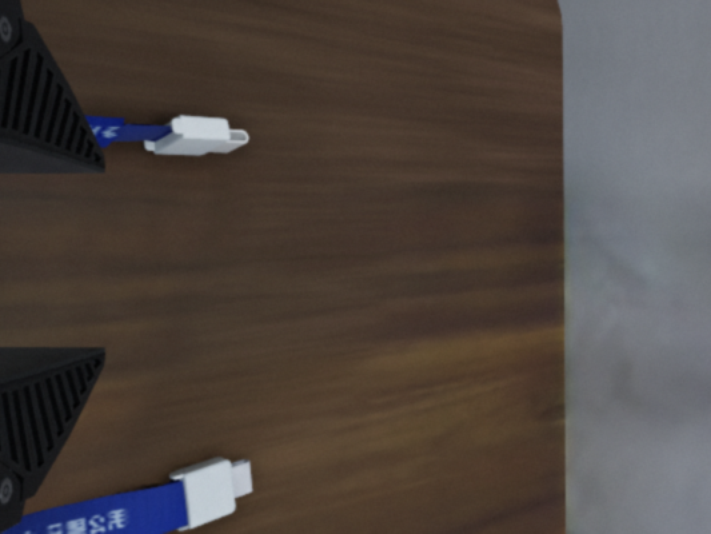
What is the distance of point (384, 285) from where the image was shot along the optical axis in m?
0.444

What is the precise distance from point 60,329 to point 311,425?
13.9cm

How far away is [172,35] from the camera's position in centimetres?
35.9

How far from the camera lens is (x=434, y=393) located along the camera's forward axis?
1.547 feet

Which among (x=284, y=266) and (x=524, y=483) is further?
(x=524, y=483)

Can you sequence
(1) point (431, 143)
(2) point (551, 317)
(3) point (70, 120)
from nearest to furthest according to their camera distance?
(3) point (70, 120), (1) point (431, 143), (2) point (551, 317)

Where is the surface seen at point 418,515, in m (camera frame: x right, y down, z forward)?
(0.036, 0.142, 0.466)

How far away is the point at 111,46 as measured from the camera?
1.119 feet

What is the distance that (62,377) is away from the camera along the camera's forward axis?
179 mm

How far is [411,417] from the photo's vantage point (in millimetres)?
460

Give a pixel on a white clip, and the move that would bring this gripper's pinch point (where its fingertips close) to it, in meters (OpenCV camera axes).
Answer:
[198, 138], offset (0.010, -0.051, 0.133)

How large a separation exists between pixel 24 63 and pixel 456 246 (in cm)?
34.1

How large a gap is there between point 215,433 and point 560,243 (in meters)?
0.277

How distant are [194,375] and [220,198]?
3.21 inches

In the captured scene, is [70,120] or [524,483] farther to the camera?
[524,483]

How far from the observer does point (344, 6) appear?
1.381ft

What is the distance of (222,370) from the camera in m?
0.380

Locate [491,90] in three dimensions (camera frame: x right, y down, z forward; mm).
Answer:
(83, -107, 496)
